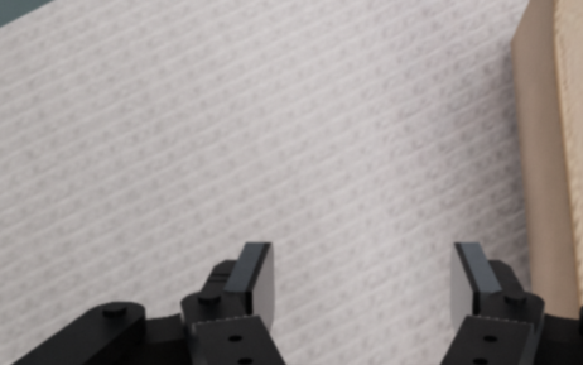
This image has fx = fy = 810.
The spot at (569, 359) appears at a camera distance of 16 cm.
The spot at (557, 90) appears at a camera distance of 25 cm.
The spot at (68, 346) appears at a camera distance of 15 cm.
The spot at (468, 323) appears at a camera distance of 15 cm.
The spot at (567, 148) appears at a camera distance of 24 cm.
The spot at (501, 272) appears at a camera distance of 20 cm.
